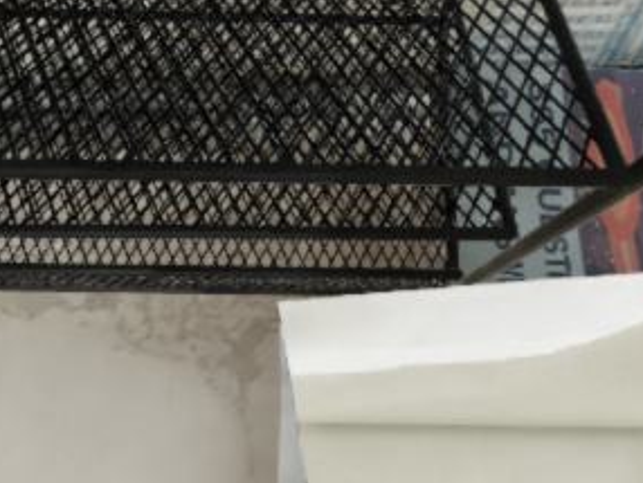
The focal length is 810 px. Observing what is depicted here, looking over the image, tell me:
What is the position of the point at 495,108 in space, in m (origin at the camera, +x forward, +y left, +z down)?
(0.378, -0.082, -0.063)

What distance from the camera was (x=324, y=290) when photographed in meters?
0.301

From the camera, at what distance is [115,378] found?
0.371 m

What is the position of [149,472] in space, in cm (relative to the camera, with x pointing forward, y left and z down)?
(36.2, 7.4, 9.7)

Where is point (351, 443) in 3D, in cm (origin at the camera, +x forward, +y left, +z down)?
(36.5, -1.3, 8.5)

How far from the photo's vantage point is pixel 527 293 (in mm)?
120

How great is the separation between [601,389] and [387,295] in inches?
9.27

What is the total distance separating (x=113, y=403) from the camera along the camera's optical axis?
0.368 m

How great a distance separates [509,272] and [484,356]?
0.164 meters

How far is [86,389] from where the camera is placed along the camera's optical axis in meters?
0.369

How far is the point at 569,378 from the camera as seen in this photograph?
30.8 centimetres

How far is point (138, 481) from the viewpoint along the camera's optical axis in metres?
0.361

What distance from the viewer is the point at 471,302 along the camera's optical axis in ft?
0.395

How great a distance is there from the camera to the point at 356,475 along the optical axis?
36.2cm
